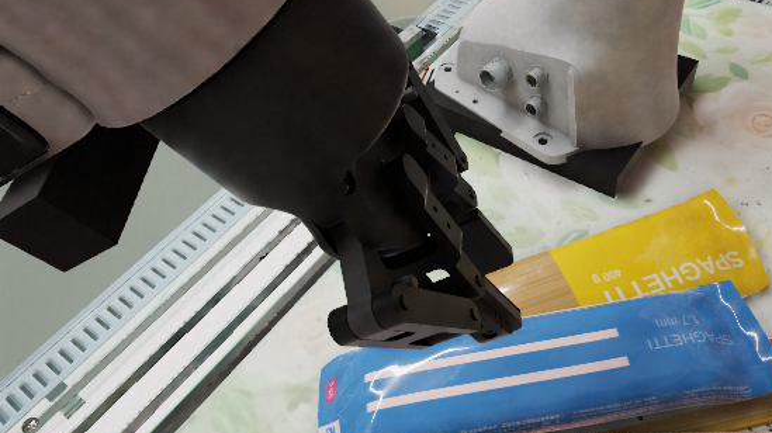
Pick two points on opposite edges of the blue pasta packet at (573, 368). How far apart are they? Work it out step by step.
Physical span ≈ 28.2 cm
Endpoints: (317, 415), (766, 334)
Span in pixels = √((766 − 317)² + (415 − 334)²) = 456 px
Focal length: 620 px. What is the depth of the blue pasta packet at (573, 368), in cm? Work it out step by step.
Depth = focal length × physical span ÷ span in pixels = 620 × 28.2 ÷ 456 = 38.3 cm
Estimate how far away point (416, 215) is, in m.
0.21
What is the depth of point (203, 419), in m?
0.43
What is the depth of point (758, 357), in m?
0.38
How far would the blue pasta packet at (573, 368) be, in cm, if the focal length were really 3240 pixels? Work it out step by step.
Depth = focal length × physical span ÷ span in pixels = 3240 × 28.2 ÷ 456 = 200.4 cm
